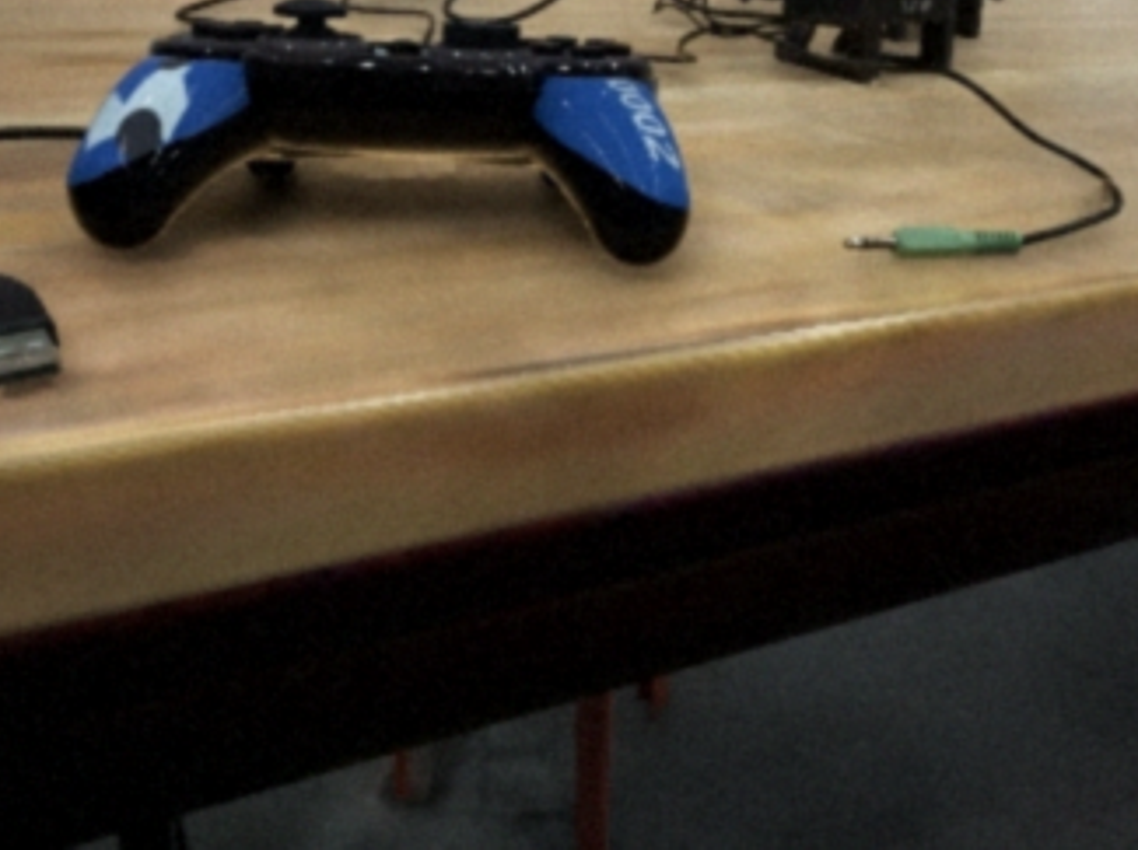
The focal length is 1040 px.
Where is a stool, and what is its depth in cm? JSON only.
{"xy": [593, 767], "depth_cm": 115.0}
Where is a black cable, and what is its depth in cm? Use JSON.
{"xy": [12, 134], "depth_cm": 31.8}
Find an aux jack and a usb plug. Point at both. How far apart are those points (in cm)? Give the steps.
Aux jack: pixel (943, 246), depth ≈ 28.1 cm
Usb plug: pixel (12, 323), depth ≈ 20.3 cm
Offset across the image ≈ 20.7 cm
Depth offset = 28.1 - 20.3 = 7.8 cm
Distance = √(offset across the image² + depth offset²) = √(20.7² + 7.8²) = 22.1 cm
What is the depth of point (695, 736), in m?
1.380
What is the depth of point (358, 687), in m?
0.253
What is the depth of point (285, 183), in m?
0.312
